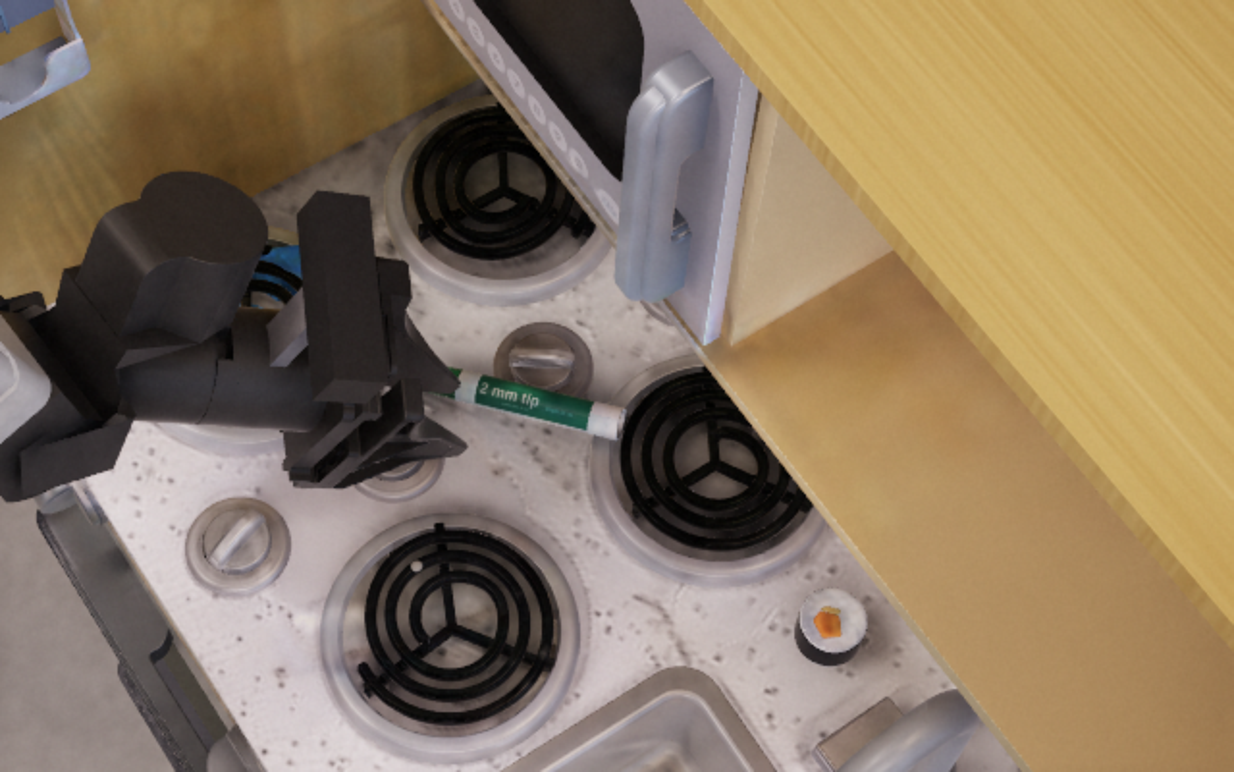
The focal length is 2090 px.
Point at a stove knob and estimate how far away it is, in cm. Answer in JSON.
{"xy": [245, 531], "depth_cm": 107.2}
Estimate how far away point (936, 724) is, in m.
0.861
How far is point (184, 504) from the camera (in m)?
1.097
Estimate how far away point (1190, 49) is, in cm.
70.1
